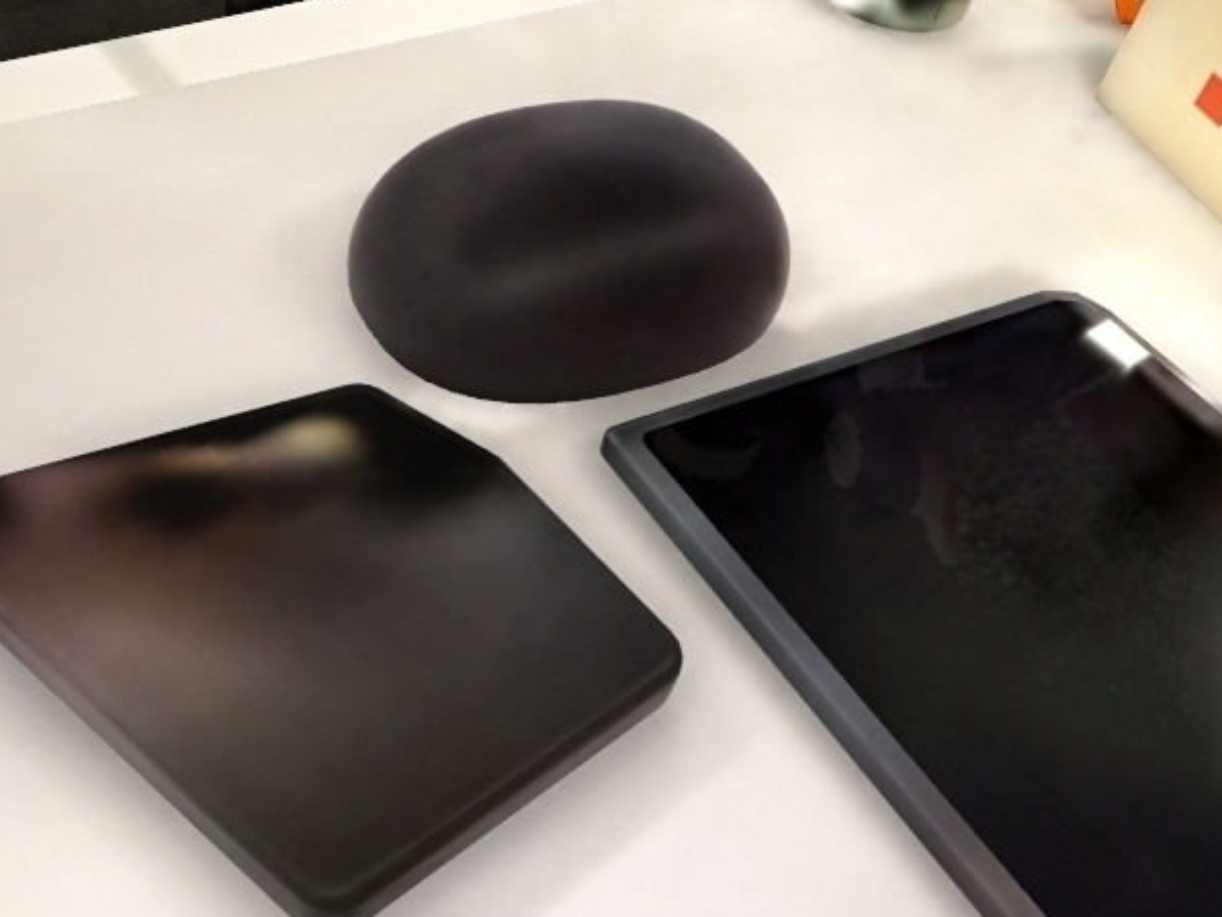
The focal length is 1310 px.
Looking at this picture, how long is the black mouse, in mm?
108 millimetres
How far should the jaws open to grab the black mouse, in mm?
71 millimetres
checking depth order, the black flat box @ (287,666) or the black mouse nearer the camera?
the black flat box
